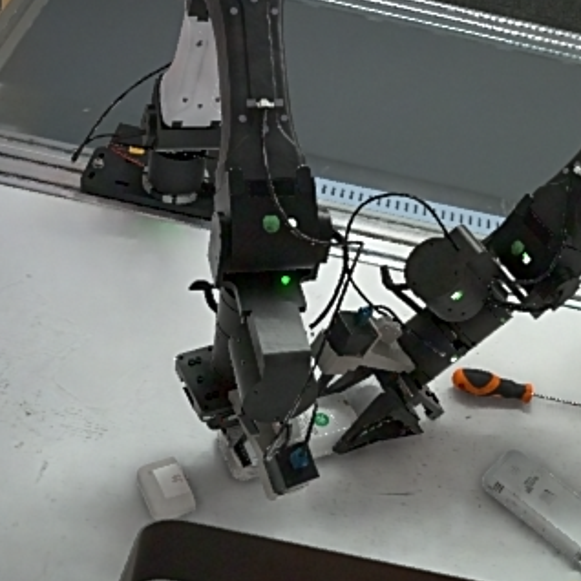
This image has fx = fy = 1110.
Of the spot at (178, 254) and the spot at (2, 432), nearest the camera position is the spot at (2, 432).
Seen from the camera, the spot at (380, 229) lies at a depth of 50.1 inches.
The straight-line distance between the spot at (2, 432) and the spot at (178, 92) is 13.7 inches.
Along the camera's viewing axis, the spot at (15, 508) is 37.9 inches out.
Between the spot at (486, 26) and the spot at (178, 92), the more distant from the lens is the spot at (486, 26).
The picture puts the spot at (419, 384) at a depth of 39.4 inches.
